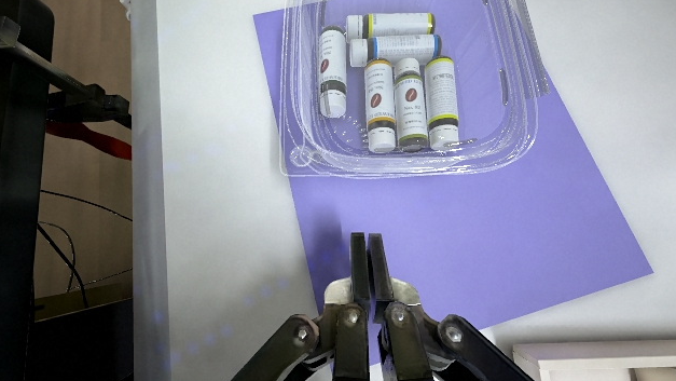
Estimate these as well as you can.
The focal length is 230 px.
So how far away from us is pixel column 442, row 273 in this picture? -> 180 mm
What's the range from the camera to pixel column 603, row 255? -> 182 mm
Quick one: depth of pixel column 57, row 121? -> 253 mm
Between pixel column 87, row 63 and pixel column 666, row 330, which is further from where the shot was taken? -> pixel column 87, row 63
